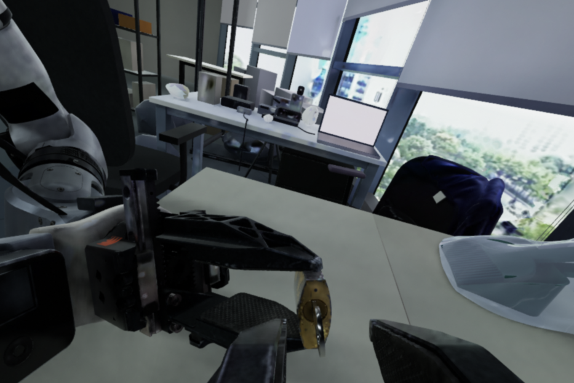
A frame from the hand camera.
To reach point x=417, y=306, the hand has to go right.
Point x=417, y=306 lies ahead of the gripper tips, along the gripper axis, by 27 cm.
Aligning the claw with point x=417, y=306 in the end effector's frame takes 17 cm right and 13 cm down.
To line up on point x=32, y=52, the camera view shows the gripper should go up.
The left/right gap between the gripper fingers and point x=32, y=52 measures 25 cm left.
